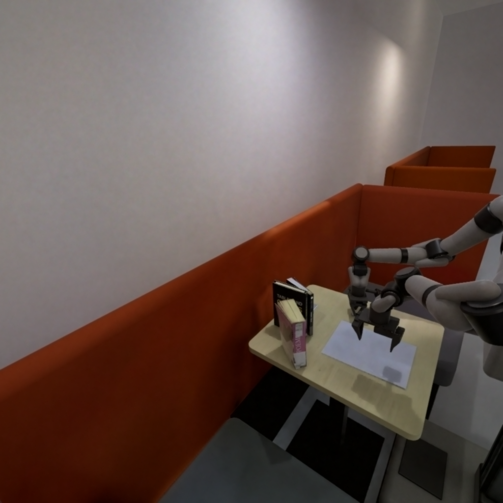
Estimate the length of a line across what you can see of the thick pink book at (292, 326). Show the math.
Real size ≈ 23.7 cm
Edge pixels: (288, 299), (300, 368)
Size in the image = √((300 − 288)² + (368 − 299)²) = 70 px
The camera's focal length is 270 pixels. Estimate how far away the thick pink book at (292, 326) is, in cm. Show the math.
Distance = focal length × real size / size in the image = 270 × 23.7 / 70 = 91.4 cm
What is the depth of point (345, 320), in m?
1.155
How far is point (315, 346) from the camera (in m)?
1.030
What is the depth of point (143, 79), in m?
0.768
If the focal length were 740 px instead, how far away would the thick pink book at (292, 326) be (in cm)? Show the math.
Distance = focal length × real size / size in the image = 740 × 23.7 / 70 = 250.5 cm
